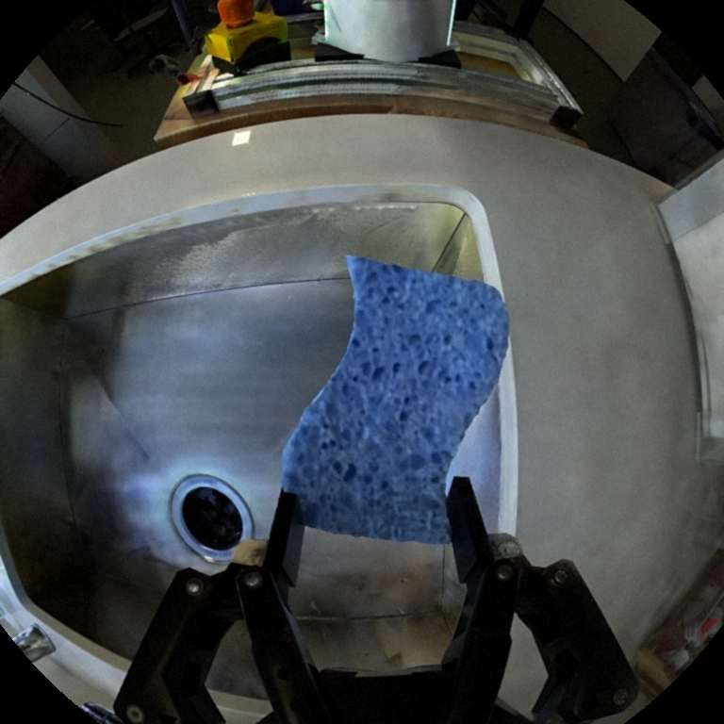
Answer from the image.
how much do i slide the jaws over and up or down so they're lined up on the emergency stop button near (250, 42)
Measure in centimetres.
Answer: The move is 13 cm to the left and 32 cm up.
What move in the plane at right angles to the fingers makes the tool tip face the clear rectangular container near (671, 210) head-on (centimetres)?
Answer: I'd say 29 cm to the right and 15 cm up.
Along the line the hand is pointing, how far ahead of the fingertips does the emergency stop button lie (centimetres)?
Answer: 26 cm in the pointing direction.
